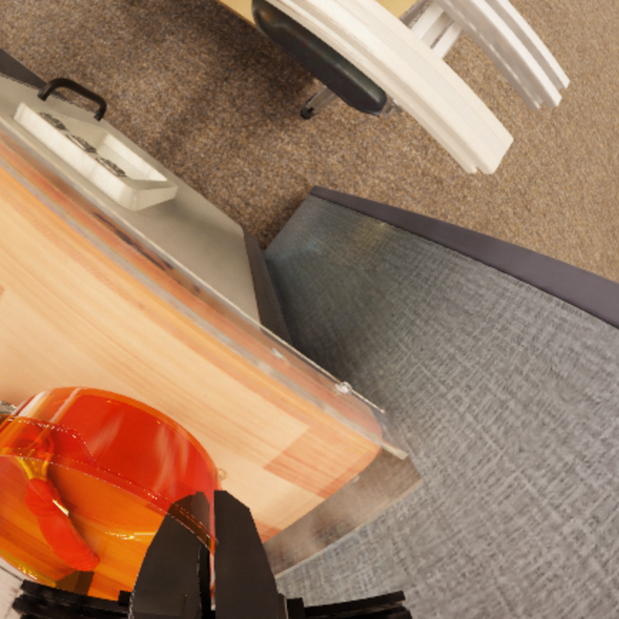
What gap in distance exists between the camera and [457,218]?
28.05 inches

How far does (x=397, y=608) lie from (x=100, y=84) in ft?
2.392

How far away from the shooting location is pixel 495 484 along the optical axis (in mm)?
144

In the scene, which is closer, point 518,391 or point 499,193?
point 518,391

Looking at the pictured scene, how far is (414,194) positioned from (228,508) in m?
0.677

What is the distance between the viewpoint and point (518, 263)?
19.8 centimetres

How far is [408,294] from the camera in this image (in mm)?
274

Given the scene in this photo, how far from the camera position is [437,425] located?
190 mm

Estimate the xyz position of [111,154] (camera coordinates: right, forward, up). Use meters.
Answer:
(-0.204, 0.332, 0.160)

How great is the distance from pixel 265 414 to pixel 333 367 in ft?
0.502

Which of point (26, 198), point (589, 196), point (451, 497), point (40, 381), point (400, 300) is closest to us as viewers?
point (26, 198)

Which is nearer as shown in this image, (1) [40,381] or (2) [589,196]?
(1) [40,381]

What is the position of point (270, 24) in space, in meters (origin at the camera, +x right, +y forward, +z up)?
(-0.010, 0.116, 0.108)

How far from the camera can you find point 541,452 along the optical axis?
5.33 inches

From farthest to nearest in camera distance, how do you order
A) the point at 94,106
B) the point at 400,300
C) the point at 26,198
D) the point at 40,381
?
the point at 94,106
the point at 400,300
the point at 40,381
the point at 26,198

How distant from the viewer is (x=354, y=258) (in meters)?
0.374

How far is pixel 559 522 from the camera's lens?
0.362ft

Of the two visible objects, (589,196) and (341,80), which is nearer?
(341,80)

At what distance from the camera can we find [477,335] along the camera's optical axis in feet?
0.664

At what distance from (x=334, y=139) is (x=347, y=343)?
1.464 feet

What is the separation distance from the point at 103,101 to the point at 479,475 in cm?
56.5

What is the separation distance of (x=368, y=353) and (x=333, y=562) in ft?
0.478

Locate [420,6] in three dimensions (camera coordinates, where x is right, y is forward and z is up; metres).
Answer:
(0.077, 0.169, 0.173)
